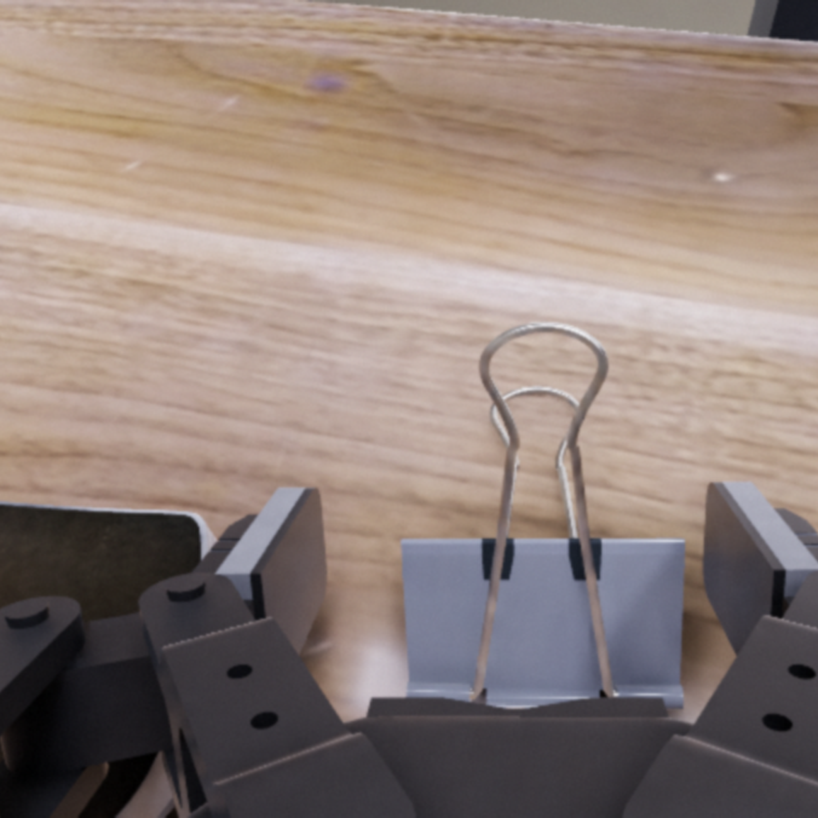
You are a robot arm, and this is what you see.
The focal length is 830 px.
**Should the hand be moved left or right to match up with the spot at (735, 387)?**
Right

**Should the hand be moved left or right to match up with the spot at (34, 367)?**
Left

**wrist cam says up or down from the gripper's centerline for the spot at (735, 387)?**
Up

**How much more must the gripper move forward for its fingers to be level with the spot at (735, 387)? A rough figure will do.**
~5 centimeters

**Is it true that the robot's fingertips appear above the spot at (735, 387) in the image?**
No

